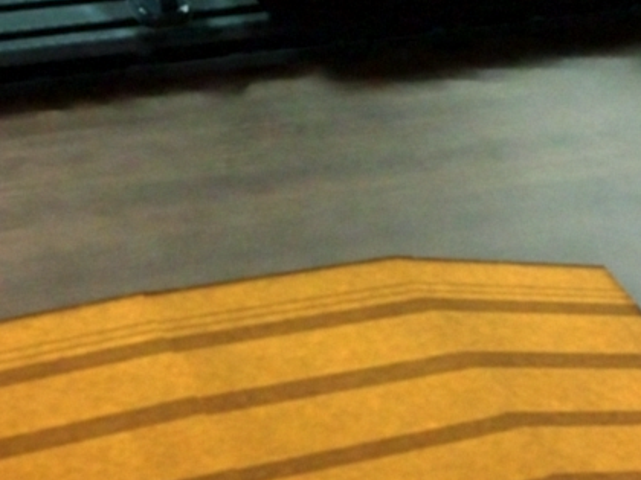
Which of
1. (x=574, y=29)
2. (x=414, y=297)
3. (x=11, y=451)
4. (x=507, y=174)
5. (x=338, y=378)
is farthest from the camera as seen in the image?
(x=574, y=29)

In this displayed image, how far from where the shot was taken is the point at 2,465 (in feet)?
1.456

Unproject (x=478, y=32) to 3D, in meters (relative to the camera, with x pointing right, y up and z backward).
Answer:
(0.059, 0.078, -0.687)

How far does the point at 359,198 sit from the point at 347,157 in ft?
0.082

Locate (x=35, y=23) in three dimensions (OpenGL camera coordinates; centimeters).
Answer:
(-9.7, 7.4, -63.4)

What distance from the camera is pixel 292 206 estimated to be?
58.6cm

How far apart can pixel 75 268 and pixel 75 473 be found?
0.118 m

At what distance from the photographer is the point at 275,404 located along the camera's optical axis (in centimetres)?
46.8

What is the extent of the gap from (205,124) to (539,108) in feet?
0.393

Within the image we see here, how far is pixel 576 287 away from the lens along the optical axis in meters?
0.544

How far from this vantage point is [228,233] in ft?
1.872

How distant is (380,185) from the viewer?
60.0cm

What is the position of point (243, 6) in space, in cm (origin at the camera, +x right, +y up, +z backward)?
(-2.7, 8.3, -65.7)

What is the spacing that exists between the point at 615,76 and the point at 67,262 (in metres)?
0.231

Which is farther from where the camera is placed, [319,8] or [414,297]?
[319,8]

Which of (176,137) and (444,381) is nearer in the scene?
(444,381)

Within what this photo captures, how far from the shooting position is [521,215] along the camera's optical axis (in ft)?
1.940

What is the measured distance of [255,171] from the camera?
60.2cm

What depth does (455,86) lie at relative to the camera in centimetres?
65.9

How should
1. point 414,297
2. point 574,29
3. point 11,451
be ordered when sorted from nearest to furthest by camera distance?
point 11,451
point 414,297
point 574,29

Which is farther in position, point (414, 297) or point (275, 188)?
point (275, 188)

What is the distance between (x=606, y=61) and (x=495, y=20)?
0.045 meters
